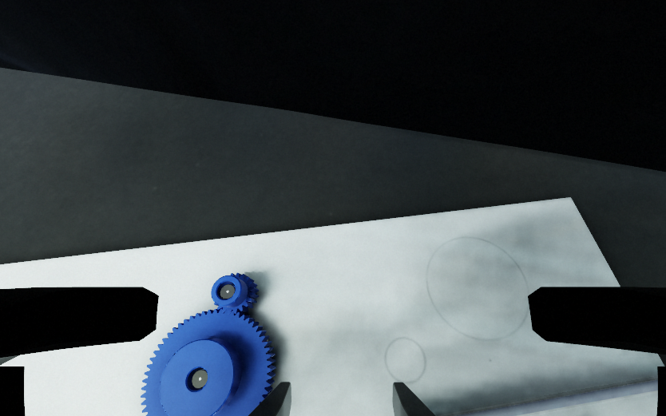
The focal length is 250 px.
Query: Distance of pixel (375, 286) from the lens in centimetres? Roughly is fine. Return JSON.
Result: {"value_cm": 15}
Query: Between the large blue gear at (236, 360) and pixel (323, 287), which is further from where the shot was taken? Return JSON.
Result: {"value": "pixel (323, 287)"}
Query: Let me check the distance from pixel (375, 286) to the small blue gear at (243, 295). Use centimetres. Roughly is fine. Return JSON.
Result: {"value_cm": 7}
